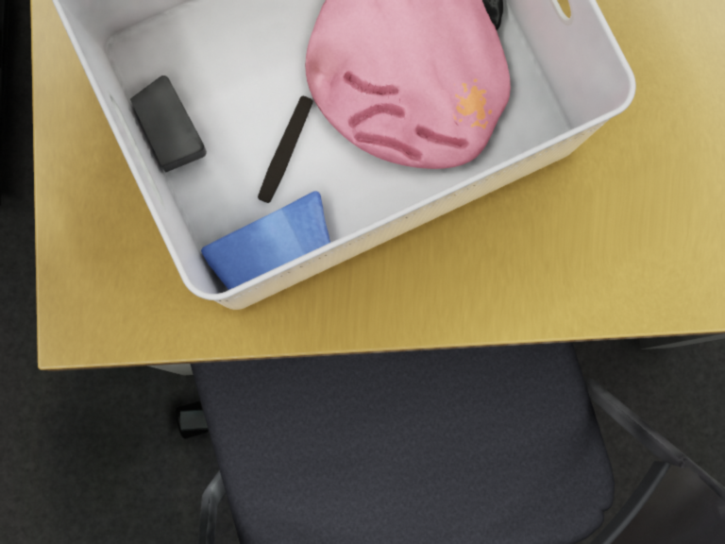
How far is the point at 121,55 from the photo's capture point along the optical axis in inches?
38.18

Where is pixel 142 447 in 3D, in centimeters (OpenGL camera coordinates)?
(-39.5, -31.4, -191.8)

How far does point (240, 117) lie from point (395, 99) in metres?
0.141

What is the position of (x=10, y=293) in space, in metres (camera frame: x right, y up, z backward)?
(-0.639, -0.039, -1.943)

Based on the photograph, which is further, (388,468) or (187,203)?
(388,468)

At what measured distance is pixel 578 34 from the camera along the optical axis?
34.54 inches

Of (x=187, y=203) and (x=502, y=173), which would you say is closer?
(x=502, y=173)

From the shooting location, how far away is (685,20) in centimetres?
99.9

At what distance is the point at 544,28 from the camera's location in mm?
936

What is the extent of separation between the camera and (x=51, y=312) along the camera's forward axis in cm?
94.1

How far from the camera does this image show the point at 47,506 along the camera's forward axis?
1.898 metres

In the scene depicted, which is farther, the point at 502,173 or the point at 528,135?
the point at 528,135

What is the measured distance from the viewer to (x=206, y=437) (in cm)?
192.4

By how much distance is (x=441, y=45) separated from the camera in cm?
96.0

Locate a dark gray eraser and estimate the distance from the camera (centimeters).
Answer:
[157, 120], 93.5 centimeters

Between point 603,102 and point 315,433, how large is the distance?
1.652 ft

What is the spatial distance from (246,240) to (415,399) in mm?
352

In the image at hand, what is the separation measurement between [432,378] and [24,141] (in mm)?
1112
